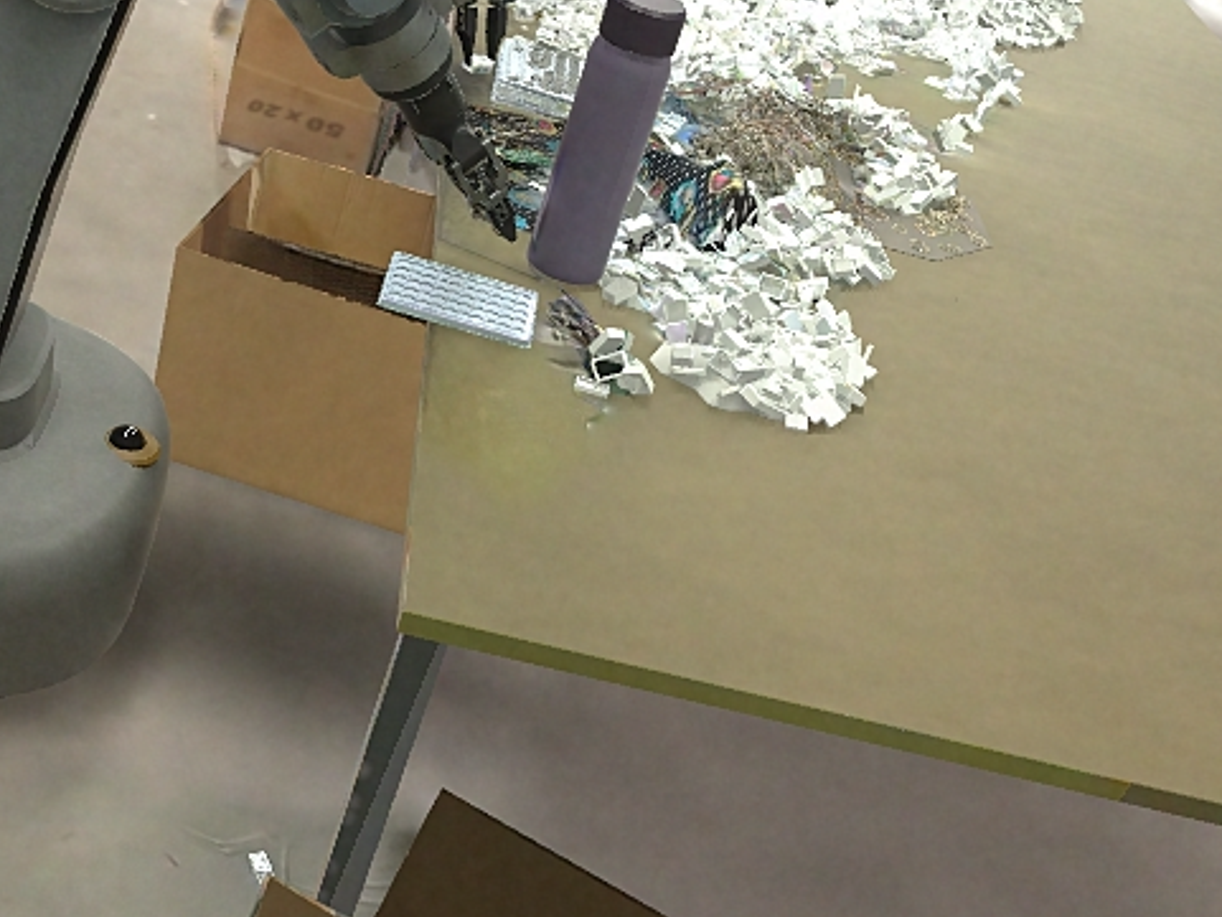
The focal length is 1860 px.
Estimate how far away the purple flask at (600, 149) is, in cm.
159.4
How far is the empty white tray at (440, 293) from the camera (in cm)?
153.8
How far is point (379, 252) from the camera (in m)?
2.710
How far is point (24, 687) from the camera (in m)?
1.988
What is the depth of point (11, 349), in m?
2.016
